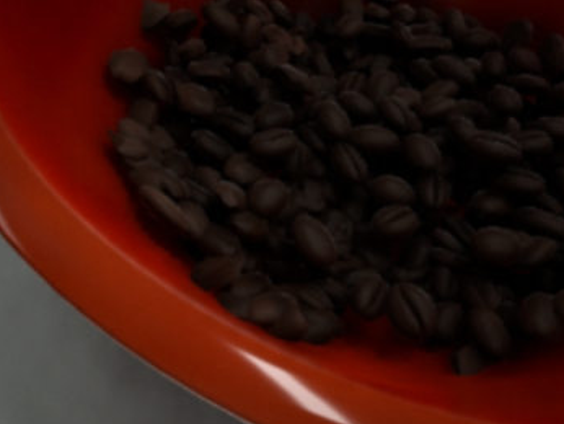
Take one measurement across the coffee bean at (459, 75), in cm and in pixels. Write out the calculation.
Physical size ≈ 1.2 cm
Edge pixels: (432, 61), (475, 84)
Size in pixels = √((475 - 432)² + (84 - 61)²) = 49 px
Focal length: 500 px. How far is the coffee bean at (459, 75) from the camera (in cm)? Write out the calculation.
Distance from the camera = focal length · physical size / size in pixels = 500 · 1.2 / 49 = 12.2 cm
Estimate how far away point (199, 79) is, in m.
0.118
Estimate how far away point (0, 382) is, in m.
0.096
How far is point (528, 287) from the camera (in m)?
0.101
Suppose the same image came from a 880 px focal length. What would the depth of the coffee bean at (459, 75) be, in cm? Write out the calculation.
Distance from the camera = focal length · physical size / size in pixels = 880 · 1.2 / 49 = 21.6 cm
